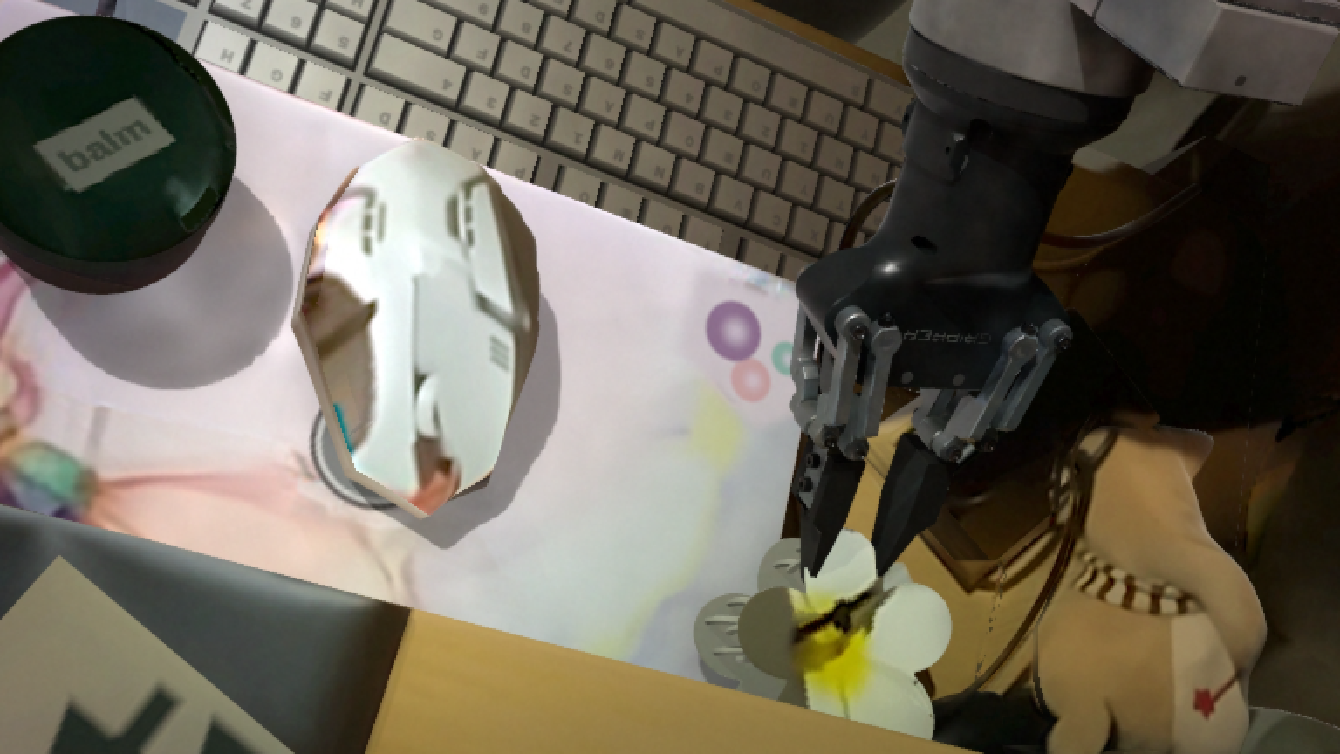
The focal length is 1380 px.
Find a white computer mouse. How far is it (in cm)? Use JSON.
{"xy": [445, 292], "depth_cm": 47.6}
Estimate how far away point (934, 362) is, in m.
0.453
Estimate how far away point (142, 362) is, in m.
0.475
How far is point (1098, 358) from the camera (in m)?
0.639
